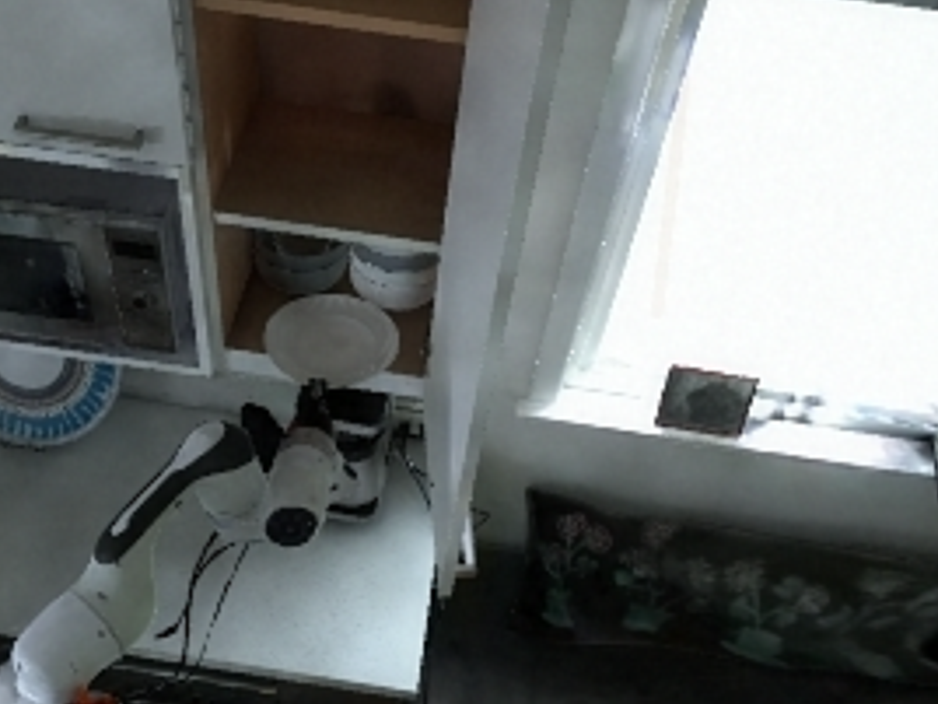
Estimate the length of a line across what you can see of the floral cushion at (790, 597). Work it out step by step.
Real size ≈ 30.3 cm
Opposite edges: (780, 665), (800, 539)
Size in the image = √((800 − 780)² + (665 − 539)²) = 128 px
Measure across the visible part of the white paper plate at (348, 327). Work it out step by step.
Real size ≈ 22.5 cm
Opposite edges: (263, 341), (398, 341)
Size in the image = 398 − 263 = 135 px
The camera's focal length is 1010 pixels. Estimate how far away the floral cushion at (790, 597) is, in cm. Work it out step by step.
Depth = focal length × real size ÷ size in the image = 1010 × 30.3 ÷ 128 = 239.1 cm
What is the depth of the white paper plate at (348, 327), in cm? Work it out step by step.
Depth = focal length × real size ÷ size in the image = 1010 × 22.5 ÷ 135 = 168.3 cm
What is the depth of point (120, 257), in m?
1.575
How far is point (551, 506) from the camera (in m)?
2.401
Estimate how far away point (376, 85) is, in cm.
166.0
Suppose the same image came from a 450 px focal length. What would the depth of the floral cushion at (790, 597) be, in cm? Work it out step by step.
Depth = focal length × real size ÷ size in the image = 450 × 30.3 ÷ 128 = 106.5 cm
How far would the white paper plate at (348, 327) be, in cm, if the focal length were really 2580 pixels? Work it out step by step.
Depth = focal length × real size ÷ size in the image = 2580 × 22.5 ÷ 135 = 430.0 cm
